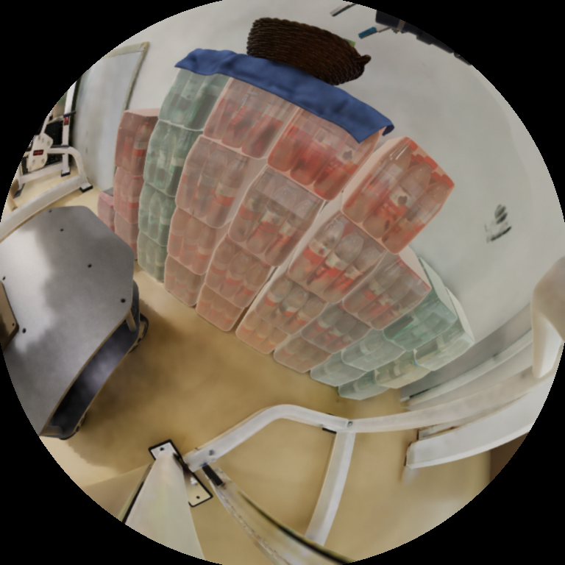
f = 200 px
proximity winner the surface at x=89, y=250 vs the surface at x=311, y=84: surface at x=311, y=84
proximity winner the surface at x=105, y=176 vs the surface at x=101, y=313: surface at x=101, y=313
the surface at x=283, y=87 depth (centimeters): 26.2
